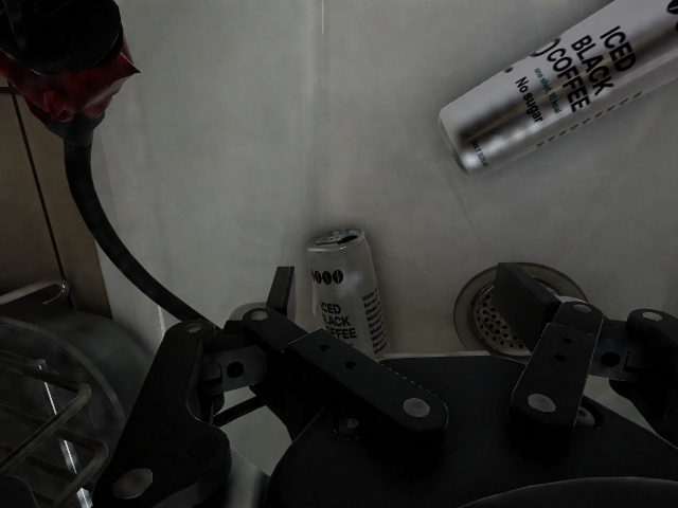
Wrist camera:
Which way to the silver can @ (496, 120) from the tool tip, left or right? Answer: right
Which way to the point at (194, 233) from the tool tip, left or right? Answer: left
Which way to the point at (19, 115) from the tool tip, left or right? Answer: left
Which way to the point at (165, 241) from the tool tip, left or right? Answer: left
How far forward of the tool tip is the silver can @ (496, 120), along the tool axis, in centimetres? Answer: 8.3 cm
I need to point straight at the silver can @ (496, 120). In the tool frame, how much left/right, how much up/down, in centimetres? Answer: right by 8.0 cm / up by 6.7 cm
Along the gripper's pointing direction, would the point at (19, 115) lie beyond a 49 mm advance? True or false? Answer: false
